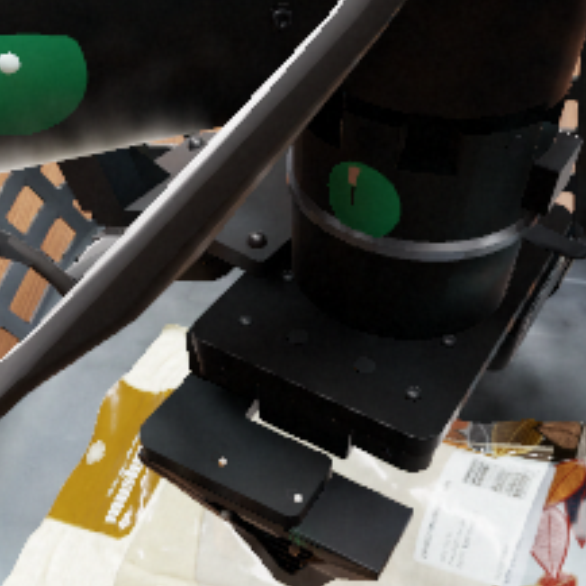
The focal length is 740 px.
Query: How far is pixel (274, 517) from where the picture was taken? A rough figure will do. Reply in plain English.
Result: 17 centimetres from the camera.
Query: Who's closer to the camera, pixel (82, 557) or pixel (230, 211)? Reply in plain English.
Result: pixel (230, 211)
Query: distance pixel (519, 141) and pixel (230, 211)
A rough figure will do. Reply in plain English.
Result: It's about 11 centimetres.
Query: Roughly how far is pixel (144, 12) from pixel (82, 557) in the actual scene? A rough figure will do. Reply in plain English.
Result: About 24 centimetres.
Query: quick q: pixel (519, 141) farther from cam than pixel (144, 12)?
Result: Yes
Query: which one closer to camera, pixel (463, 425) or pixel (498, 255)? Reply in plain English.
Result: Looks like pixel (498, 255).
Query: Give me the direct distance from pixel (498, 255) to pixel (274, 517). A rough figure will do. Reply in plain English.
Result: Around 8 centimetres.
